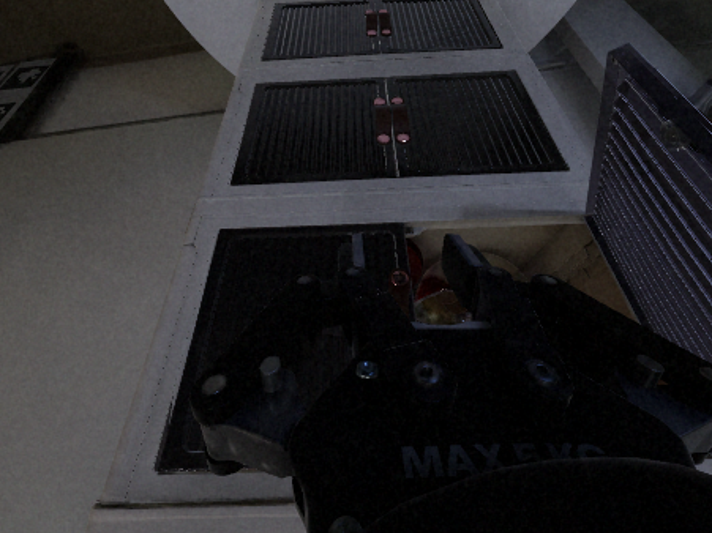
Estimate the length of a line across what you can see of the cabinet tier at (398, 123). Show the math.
Actual size ≈ 45.9 cm
Edges: (218, 132), (566, 115)
Size in the image = √((566 - 218)² + (132 - 115)²) = 348 px
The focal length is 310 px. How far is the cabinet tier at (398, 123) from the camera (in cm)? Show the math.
Distance from the camera = focal length · actual size / size in the image = 310 · 45.9 / 348 = 40.9 cm
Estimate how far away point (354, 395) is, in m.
0.071
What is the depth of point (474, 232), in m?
0.414
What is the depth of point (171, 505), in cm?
20.3
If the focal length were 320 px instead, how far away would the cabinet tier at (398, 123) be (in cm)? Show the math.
Distance from the camera = focal length · actual size / size in the image = 320 · 45.9 / 348 = 42.2 cm
